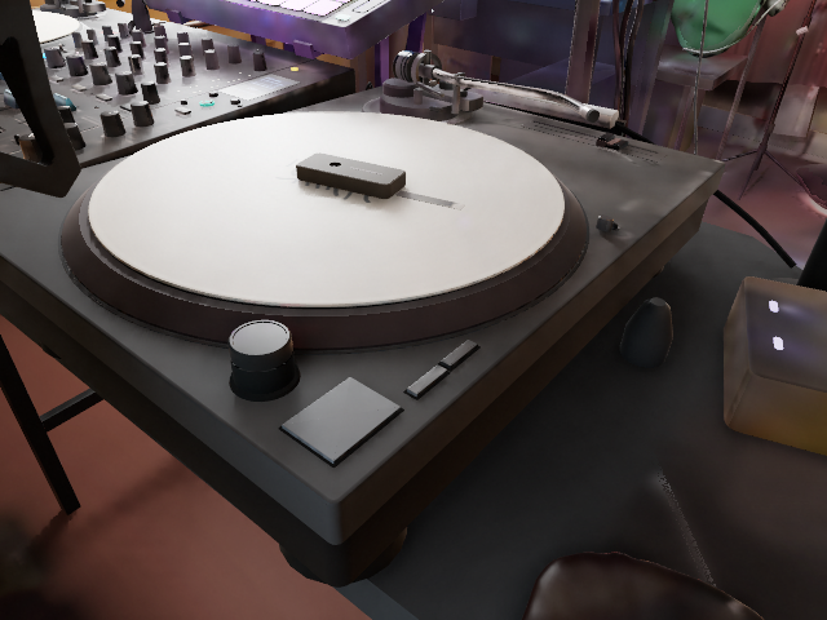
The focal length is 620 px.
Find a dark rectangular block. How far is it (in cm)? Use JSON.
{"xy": [317, 163], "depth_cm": 40.6}
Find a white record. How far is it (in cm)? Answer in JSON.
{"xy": [230, 193], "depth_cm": 38.8}
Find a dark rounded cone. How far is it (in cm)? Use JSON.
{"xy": [649, 324], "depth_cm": 41.8}
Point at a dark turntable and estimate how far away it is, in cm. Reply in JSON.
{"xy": [365, 392], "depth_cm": 25.9}
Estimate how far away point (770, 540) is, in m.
0.323
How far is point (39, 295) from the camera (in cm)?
32.8
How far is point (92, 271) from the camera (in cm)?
32.0
